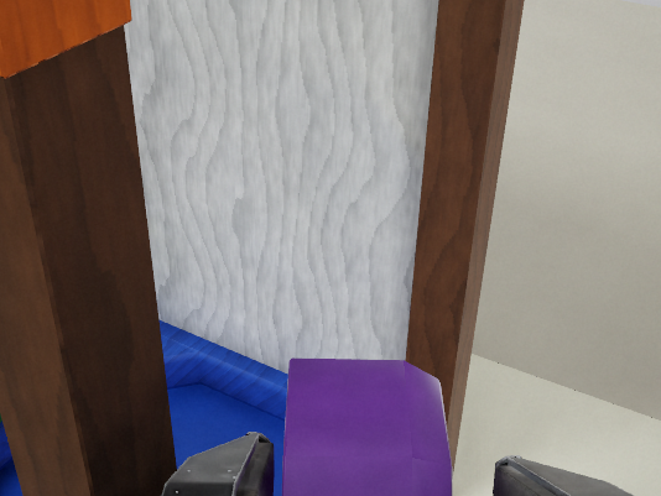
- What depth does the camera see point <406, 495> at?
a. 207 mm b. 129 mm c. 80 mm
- c. 80 mm
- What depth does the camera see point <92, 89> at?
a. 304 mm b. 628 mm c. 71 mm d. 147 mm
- c. 71 mm
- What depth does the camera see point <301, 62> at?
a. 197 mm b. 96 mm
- a. 197 mm
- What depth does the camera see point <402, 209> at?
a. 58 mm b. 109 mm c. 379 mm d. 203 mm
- d. 203 mm
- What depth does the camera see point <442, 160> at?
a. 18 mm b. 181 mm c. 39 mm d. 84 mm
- b. 181 mm
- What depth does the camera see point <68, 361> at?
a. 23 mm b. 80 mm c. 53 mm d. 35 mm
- b. 80 mm
